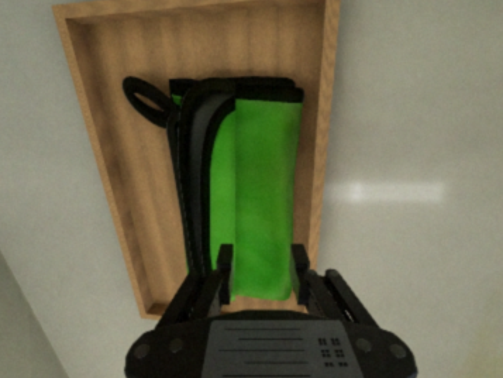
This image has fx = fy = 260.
What's the approach distance from the fingertips to the green cloth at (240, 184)? [meters] No need to be exact. 0.08 m
In tool terms, how much left/right and up/down until the tool tip points at the green cloth? [meters] No need to be exact. left 0.02 m, then up 0.02 m
Should the hand be moved left or right to match up with the wooden tray wall at (109, 9)? left
Camera distance of the wooden tray wall at (109, 9)? [meters] No need to be exact. 0.17 m
